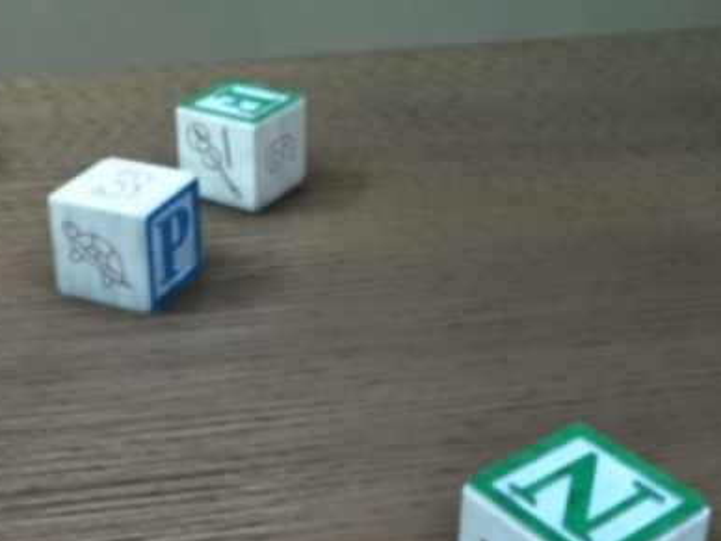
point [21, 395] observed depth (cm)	28
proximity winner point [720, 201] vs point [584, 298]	point [584, 298]
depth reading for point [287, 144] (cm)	37
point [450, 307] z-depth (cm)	32
